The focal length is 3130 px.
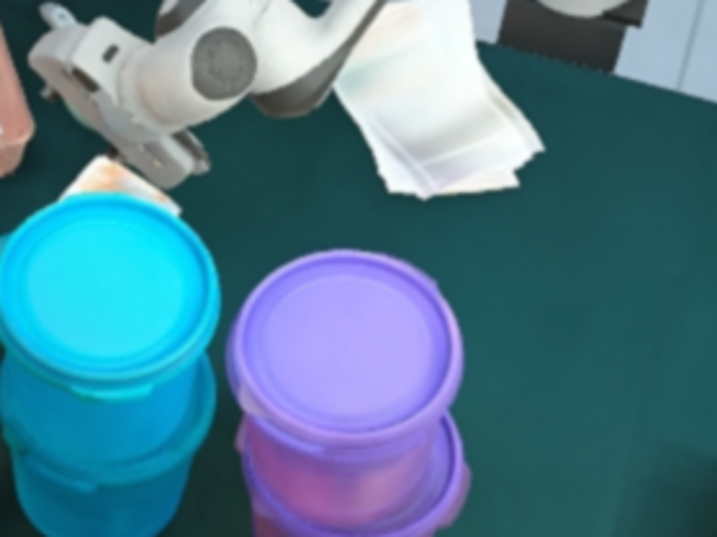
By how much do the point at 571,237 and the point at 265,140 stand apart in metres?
0.35

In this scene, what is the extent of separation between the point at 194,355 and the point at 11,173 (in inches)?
23.56

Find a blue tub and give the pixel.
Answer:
[39, 396]

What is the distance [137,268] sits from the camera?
2894mm

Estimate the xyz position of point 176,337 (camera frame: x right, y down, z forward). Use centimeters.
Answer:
(-16.6, 6.3, 285.7)

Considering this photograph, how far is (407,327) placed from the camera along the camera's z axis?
2881 millimetres

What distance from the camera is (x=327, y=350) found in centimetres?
286.3

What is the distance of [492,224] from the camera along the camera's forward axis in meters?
3.41

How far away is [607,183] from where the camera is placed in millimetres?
3462

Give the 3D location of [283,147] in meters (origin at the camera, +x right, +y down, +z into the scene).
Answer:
(-0.082, -0.133, 3.441)

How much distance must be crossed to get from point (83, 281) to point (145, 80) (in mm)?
234

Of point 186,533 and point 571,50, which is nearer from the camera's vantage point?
point 186,533

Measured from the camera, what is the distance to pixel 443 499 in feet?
9.79

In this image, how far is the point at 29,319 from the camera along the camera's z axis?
285.1cm

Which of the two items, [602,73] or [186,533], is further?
[602,73]

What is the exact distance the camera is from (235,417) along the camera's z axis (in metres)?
3.24

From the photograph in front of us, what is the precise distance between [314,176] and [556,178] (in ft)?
0.87
